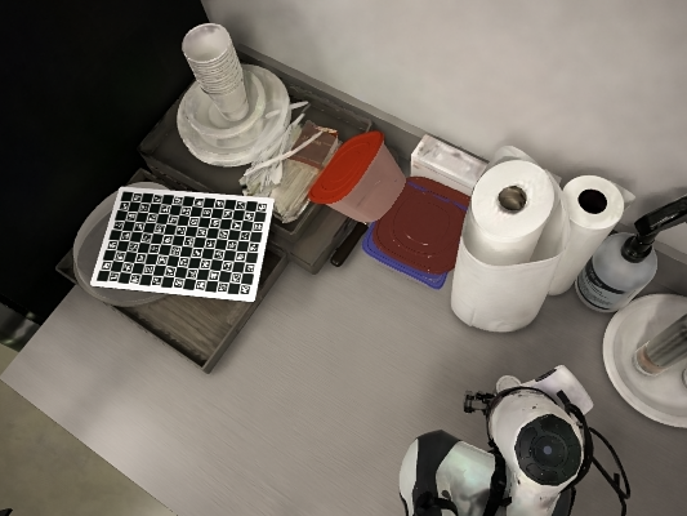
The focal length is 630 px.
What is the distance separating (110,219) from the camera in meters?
1.15

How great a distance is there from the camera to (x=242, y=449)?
1.07 metres

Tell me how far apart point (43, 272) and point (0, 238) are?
14.5 centimetres

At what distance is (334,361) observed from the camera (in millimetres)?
1118

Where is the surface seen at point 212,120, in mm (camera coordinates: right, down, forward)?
(-261, -273, 1244)

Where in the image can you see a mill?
(638, 356)

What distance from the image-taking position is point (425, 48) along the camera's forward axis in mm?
978

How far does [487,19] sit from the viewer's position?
85.5 cm

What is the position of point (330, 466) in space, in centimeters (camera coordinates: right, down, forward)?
(-2.2, 34.9, 104.9)

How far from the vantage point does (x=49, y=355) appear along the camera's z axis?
1.17 m

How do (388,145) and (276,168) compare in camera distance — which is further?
(388,145)

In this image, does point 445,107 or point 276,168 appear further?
point 276,168

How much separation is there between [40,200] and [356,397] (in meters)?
0.65

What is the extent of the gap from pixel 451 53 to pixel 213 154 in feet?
1.66

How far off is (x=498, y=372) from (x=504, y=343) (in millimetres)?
53

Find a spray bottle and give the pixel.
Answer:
(606,285)

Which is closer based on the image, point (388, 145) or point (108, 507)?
point (388, 145)

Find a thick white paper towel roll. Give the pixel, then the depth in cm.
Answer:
(505,297), 95.7 cm

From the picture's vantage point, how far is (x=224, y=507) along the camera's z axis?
103.8cm

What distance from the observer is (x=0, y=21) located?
0.88 metres
